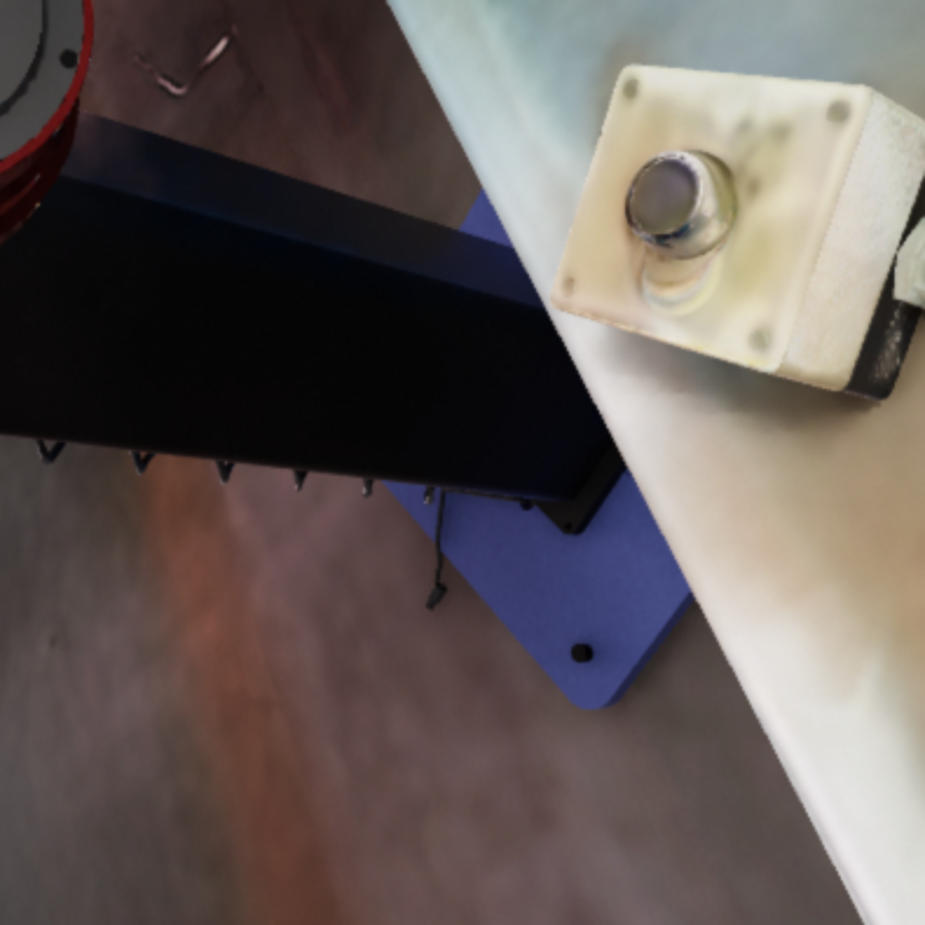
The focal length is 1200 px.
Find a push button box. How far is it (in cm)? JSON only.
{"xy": [675, 214], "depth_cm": 30.6}
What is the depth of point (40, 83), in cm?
25.0
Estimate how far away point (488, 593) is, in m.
1.11
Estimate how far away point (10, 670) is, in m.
1.89
